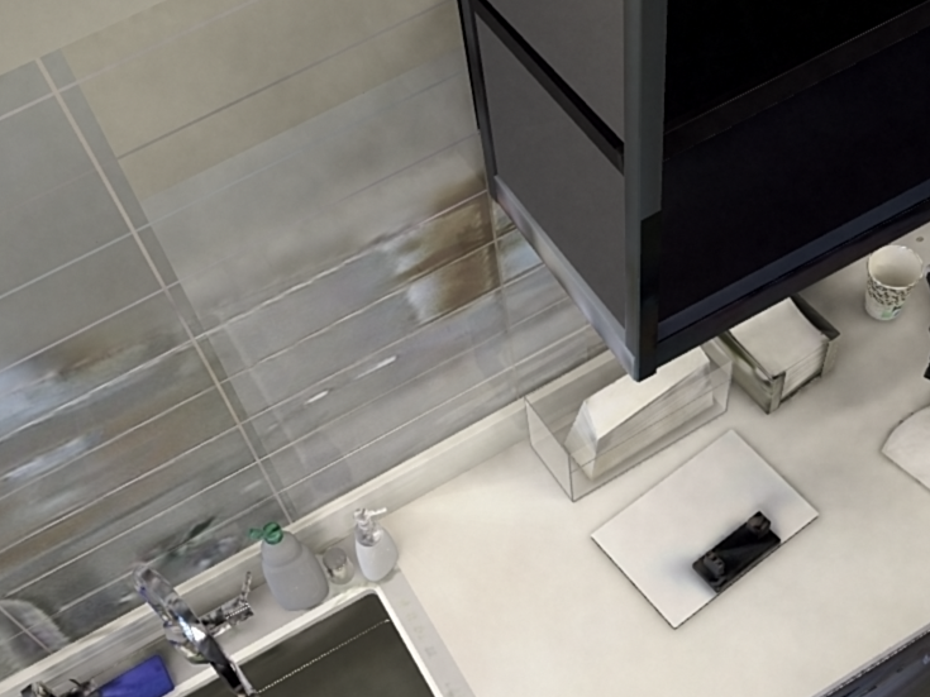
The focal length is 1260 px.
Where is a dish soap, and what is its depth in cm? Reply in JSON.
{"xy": [280, 564], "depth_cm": 184.5}
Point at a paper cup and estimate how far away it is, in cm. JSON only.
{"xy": [897, 261], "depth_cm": 210.3}
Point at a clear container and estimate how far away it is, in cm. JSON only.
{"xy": [575, 471], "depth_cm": 194.6}
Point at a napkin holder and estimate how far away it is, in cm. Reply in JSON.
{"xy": [766, 388], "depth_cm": 201.8}
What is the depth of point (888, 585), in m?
1.90
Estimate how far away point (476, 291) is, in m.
1.73
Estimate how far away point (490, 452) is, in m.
2.06
